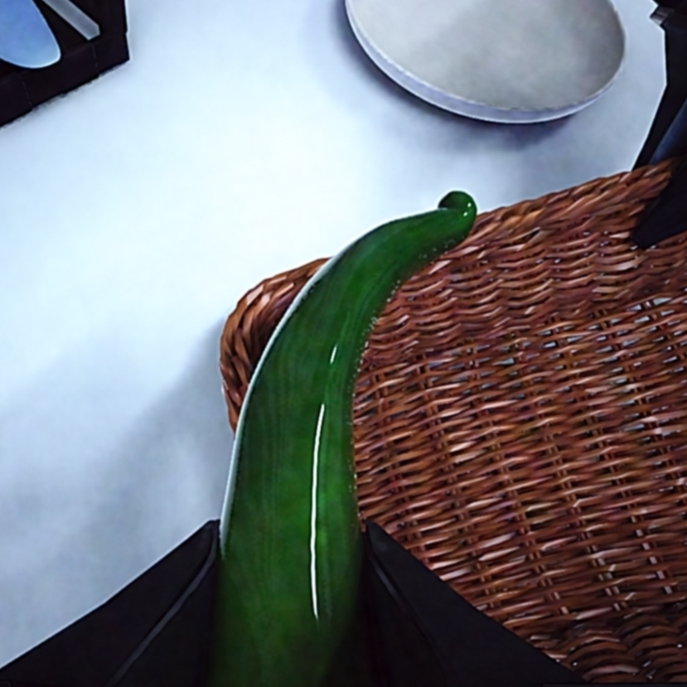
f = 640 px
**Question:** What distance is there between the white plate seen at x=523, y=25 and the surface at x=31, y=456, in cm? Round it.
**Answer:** 43

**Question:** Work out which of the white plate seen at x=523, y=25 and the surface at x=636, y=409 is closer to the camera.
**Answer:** surface at x=636, y=409

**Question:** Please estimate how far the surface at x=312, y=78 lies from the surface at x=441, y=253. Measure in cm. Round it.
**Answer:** 29

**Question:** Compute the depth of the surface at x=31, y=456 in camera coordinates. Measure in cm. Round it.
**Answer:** 28

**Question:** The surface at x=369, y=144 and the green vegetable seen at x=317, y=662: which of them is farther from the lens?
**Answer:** surface at x=369, y=144

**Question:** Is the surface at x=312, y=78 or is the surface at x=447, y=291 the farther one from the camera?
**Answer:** surface at x=312, y=78

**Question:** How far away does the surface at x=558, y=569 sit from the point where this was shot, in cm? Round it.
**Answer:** 25

